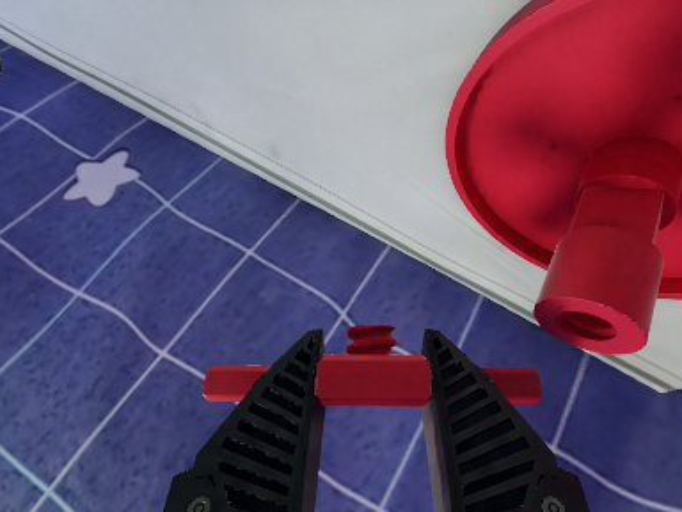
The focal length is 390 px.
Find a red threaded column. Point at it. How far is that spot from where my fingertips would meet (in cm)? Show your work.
Where the fingertips would meet: pixel (373, 357), depth ≈ 12.6 cm
Red threaded column: pixel (590, 294), depth ≈ 15.1 cm
Ahead = object depth - fingertip depth = 15.1 - 12.6 = 2.5 cm
Right of the fingertips ≈ 8.4 cm
Down from the fingertips ≈ -1.8 cm
Distance = √(ahead² + right² + down²) = √(2.5² + 8.4² + (-1.8)²) = 8.9 cm
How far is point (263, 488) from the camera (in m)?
0.087
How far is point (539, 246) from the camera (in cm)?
28.6
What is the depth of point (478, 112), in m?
0.223
